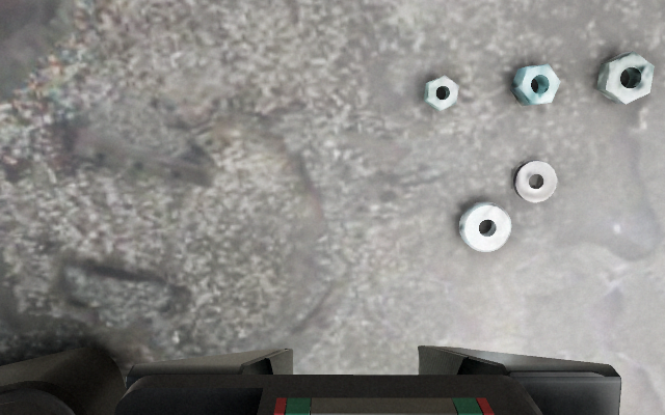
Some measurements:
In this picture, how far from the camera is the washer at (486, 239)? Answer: approximately 0.259 meters
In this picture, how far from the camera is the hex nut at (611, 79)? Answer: approximately 0.248 meters
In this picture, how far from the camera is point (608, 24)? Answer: approximately 0.255 meters
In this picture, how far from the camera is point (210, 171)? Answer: approximately 0.260 meters
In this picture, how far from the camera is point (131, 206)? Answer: approximately 0.263 meters
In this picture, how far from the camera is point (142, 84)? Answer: approximately 0.255 meters
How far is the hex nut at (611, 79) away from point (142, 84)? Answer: approximately 0.199 meters
